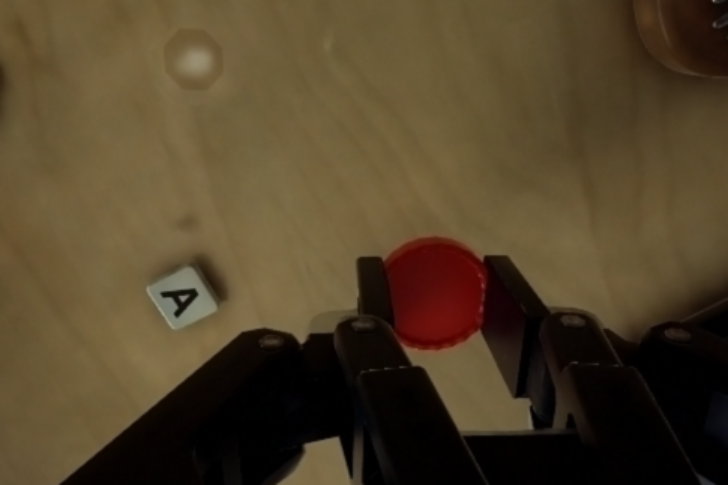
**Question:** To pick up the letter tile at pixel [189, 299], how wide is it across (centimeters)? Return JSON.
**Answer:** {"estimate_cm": 1.9}

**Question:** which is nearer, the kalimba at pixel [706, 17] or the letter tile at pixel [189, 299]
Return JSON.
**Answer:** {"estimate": "kalimba"}

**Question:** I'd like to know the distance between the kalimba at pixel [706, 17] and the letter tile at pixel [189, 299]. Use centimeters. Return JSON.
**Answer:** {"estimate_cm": 17.7}

